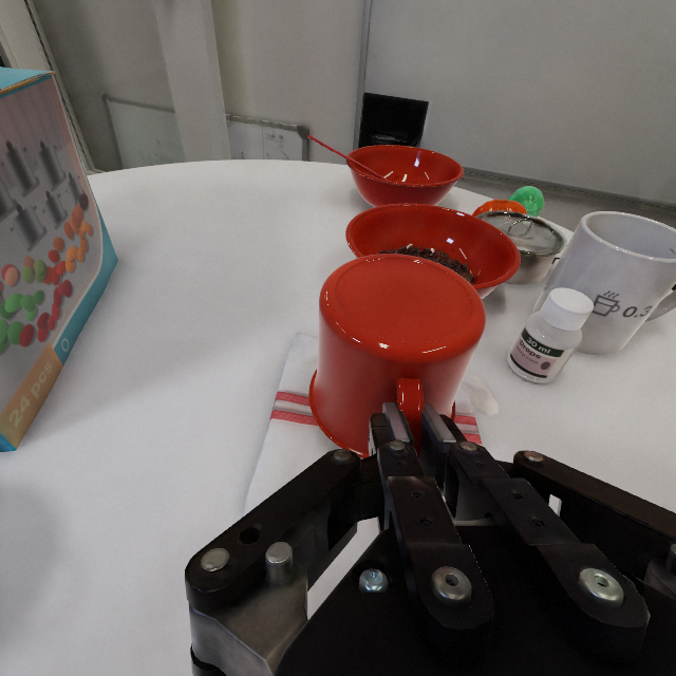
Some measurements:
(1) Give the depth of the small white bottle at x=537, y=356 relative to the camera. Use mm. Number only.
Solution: 278
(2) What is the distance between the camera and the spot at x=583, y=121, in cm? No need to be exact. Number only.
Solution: 102
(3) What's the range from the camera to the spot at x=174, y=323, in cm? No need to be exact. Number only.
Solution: 32
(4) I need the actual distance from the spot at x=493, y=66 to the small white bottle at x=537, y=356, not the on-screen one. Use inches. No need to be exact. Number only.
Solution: 43
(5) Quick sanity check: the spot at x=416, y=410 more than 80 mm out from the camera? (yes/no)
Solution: yes
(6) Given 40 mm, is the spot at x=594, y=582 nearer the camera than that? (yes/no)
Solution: no
